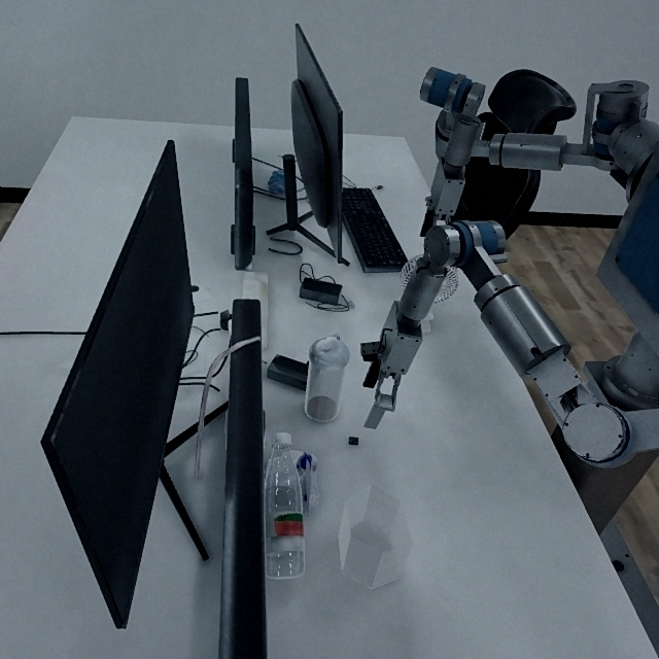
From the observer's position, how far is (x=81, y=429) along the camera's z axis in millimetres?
561

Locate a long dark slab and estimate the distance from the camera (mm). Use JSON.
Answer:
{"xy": [240, 638], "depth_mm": 586}

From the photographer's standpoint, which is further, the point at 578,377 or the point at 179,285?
the point at 179,285

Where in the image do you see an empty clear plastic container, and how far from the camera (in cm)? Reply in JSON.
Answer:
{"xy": [374, 556], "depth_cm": 85.3}

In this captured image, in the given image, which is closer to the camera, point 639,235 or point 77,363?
point 77,363

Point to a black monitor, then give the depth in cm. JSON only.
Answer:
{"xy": [147, 324], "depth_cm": 81.2}

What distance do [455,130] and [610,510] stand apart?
838mm

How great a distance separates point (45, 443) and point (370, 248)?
1.226 metres

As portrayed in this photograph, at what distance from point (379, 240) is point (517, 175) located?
448mm

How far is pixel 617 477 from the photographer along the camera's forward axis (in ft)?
3.782

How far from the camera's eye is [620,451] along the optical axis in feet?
2.216

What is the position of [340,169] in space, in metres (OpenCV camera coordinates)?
(0.023, -0.337, 1.237)

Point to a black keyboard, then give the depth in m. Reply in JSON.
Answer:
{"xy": [374, 248], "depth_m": 1.630}

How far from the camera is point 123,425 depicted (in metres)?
0.700

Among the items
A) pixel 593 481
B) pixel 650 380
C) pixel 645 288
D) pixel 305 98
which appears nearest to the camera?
pixel 645 288

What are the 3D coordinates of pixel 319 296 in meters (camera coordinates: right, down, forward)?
(-0.024, -0.082, 1.436)

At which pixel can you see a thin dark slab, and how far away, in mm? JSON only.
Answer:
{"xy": [242, 129], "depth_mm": 1591}

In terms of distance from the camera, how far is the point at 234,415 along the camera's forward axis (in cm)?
80.9

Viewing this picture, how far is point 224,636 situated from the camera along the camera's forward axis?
586 millimetres

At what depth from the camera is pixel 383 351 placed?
935mm

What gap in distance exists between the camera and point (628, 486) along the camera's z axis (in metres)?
1.179

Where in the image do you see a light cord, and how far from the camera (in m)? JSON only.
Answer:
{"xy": [208, 381], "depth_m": 0.910}

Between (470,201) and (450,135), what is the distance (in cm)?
88.8
